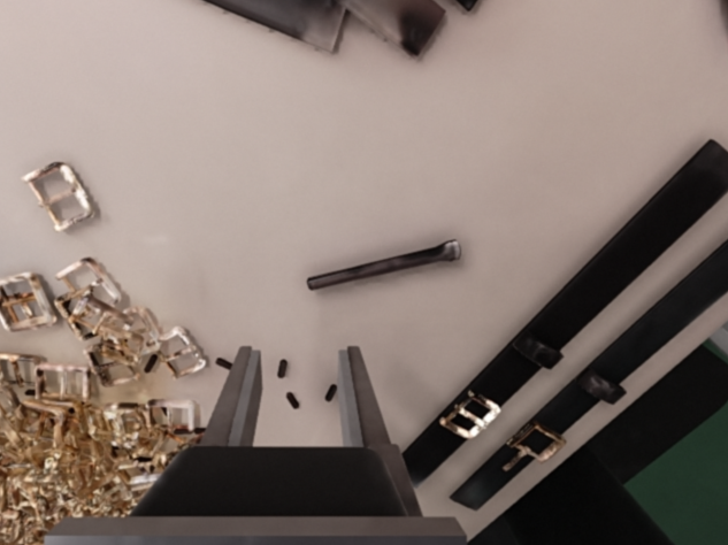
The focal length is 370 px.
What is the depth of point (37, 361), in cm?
17.8
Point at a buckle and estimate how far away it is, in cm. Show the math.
Position in the image: (77, 189)
Edge pixels: (40, 206), (79, 182)
Apparent span = sqrt((79 - 40)^2 + (206 - 182)^2) = 46 px
Physical span ≈ 1.9 cm
Depth = focal length * physical span / apparent span = 370 * 1.9 / 46 = 15.3 cm
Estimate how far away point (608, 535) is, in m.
0.407
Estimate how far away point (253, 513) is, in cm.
2.9
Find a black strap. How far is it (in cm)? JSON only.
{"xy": [562, 309], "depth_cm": 16.5}
